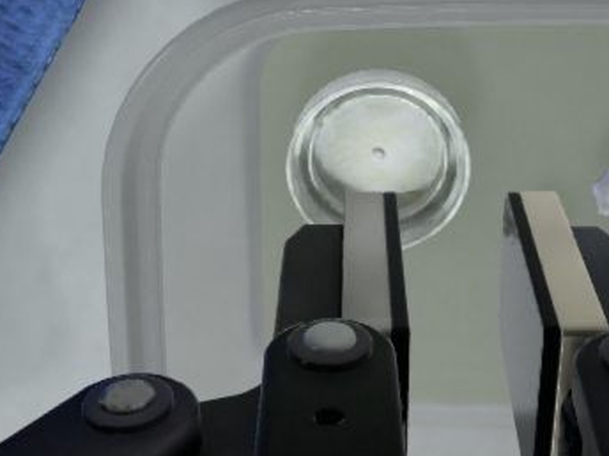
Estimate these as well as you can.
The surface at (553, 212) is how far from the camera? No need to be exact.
~5 in
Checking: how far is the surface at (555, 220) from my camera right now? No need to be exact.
~5 in
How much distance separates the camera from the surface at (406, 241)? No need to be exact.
~8 in
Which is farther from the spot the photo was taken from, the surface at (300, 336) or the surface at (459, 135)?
The surface at (459, 135)
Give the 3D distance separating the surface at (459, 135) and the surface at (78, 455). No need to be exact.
~4 in
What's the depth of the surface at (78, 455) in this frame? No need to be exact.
~4 in
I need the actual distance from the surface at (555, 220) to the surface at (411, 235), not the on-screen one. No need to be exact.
~3 in
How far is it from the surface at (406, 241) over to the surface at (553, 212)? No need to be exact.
~3 in
